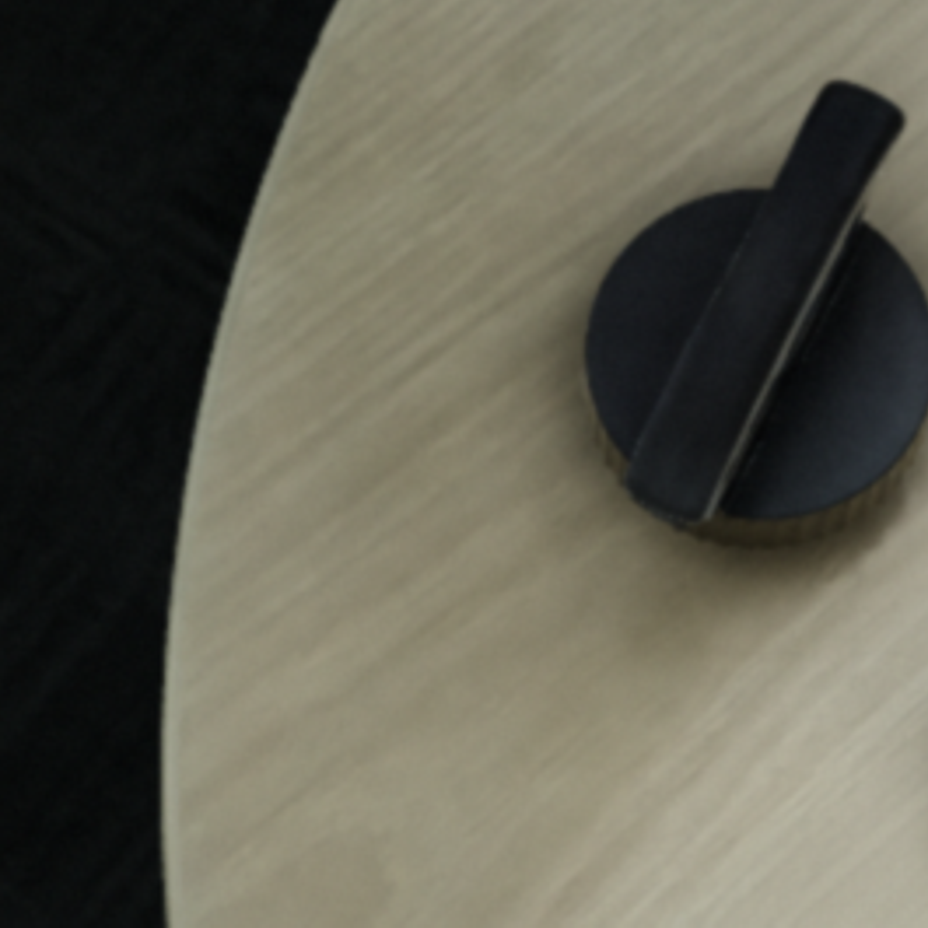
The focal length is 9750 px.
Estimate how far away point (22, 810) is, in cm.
255.6
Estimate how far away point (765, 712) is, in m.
1.87
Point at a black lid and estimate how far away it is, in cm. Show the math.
Location: (719, 425)
Opposite edges: (585, 345), (926, 297)
Apparent span = √((926 - 585)² + (345 - 297)²) = 344 px
Actual span ≈ 6.6 cm
Distance = focal length · actual span / apparent span = 9750 · 6.6 / 344 = 187.1 cm
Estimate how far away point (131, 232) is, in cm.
261.2
